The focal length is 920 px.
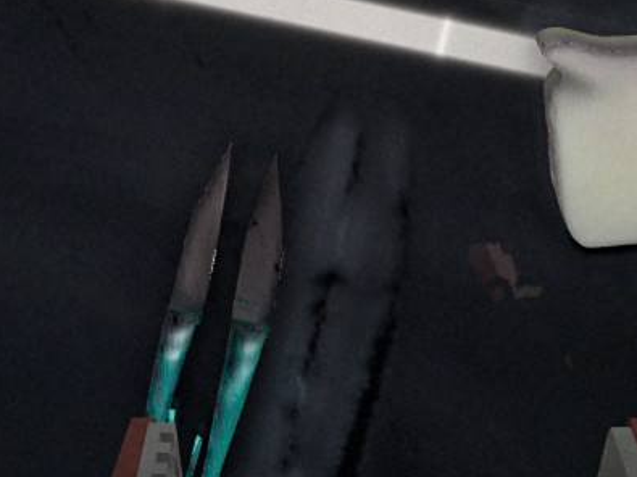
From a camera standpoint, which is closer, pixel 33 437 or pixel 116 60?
pixel 116 60

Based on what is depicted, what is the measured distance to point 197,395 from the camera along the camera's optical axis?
20.5 centimetres

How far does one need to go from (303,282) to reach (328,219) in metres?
0.01

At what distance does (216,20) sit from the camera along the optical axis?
173 mm

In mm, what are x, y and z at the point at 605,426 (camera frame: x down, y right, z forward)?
(42, 64, 203)

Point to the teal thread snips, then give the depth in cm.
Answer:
(262, 269), 18.9 cm

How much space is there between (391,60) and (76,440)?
112 mm

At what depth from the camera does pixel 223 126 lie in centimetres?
18.1

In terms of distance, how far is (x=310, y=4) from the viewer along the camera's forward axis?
0.17 m

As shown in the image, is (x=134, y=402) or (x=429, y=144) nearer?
(x=429, y=144)

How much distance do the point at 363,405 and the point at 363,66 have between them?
75 millimetres

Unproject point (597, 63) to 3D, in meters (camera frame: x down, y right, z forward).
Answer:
(-0.032, 0.051, 0.168)

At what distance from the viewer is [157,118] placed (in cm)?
18.1

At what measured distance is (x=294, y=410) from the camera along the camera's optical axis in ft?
0.67

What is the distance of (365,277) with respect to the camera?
0.19 m

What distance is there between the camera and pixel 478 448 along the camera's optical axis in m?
0.21

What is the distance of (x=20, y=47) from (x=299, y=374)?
88 mm

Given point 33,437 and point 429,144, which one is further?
point 33,437
